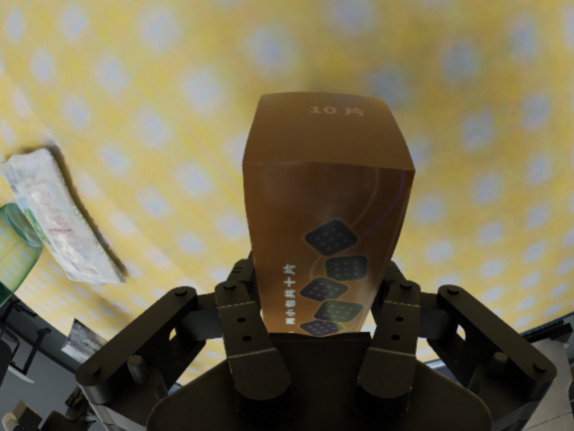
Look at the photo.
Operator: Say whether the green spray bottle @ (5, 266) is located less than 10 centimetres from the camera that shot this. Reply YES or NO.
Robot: NO
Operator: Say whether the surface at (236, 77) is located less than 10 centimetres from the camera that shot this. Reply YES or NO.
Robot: NO
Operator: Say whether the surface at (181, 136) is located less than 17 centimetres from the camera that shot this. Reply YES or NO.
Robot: NO
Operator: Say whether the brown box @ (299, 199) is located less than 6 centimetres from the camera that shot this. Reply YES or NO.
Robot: NO
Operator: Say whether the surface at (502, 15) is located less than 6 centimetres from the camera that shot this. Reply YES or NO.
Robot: NO
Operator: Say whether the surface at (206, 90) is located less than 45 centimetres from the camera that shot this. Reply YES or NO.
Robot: YES
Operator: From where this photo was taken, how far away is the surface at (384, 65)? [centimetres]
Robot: 16.9 centimetres
